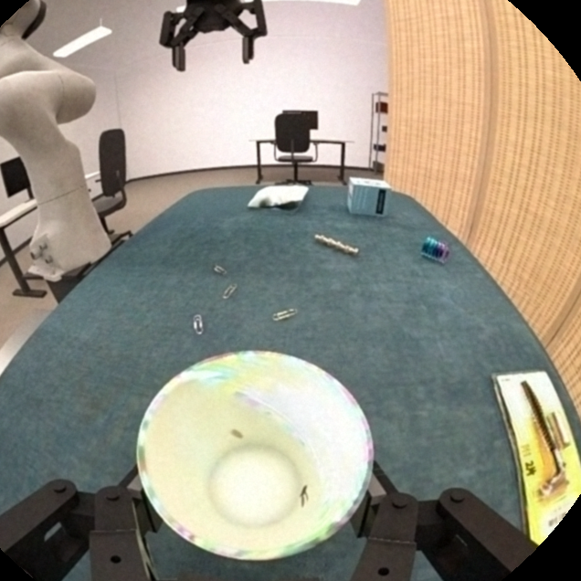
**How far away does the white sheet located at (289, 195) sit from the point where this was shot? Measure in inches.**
21.1 inches from the camera.

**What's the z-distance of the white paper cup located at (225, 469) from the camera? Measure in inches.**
Depth: 4.9 inches.

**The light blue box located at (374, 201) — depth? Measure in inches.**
About 20.7 inches from the camera.

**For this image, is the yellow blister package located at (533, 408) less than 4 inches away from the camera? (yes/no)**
No.

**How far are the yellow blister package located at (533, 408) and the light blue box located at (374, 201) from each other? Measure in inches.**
Just about 19.1 inches.

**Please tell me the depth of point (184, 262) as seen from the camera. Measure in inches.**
Maybe 14.7 inches.

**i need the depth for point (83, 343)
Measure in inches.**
It's roughly 8.9 inches from the lens.

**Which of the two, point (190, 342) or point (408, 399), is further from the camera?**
Point (190, 342) is deeper.

